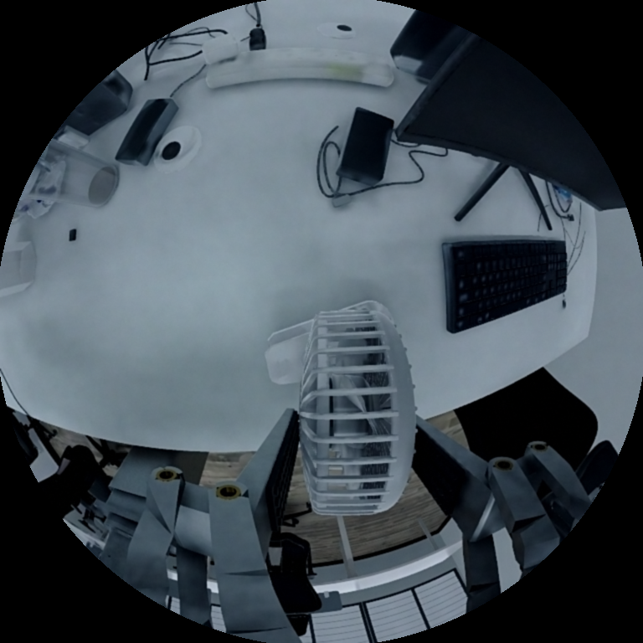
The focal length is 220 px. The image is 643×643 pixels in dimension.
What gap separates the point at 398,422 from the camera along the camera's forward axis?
7.5cm

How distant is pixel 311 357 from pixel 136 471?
1.604ft

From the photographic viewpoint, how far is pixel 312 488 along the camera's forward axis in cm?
7.6

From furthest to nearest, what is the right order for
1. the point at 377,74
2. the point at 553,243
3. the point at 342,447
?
1. the point at 553,243
2. the point at 377,74
3. the point at 342,447

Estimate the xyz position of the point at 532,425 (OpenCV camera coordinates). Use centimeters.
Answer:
(57.4, 28.4, 37.1)

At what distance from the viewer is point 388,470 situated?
7.3 cm

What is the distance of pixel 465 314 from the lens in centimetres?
28.0

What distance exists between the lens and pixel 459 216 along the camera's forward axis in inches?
9.96

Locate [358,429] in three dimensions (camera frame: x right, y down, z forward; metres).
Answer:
(0.021, 0.060, 0.113)

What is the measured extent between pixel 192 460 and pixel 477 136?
713mm

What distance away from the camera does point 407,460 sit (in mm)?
72

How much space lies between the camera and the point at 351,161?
0.658 feet

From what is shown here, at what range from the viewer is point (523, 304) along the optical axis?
0.299m

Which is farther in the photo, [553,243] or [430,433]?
[553,243]

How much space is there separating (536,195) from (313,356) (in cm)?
52.4

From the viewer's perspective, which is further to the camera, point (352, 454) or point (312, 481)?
point (352, 454)

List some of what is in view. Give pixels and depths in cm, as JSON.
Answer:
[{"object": "black keyboard", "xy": [476, 270], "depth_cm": 26.6}, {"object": "black power adapter", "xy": [372, 156], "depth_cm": 20.1}, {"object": "white power strip", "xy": [286, 69], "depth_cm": 15.7}, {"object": "clear tumbler", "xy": [104, 189], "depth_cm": 16.0}, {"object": "small white desk fan", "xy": [342, 417], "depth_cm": 7.7}]

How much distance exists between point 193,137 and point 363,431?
35.8 centimetres
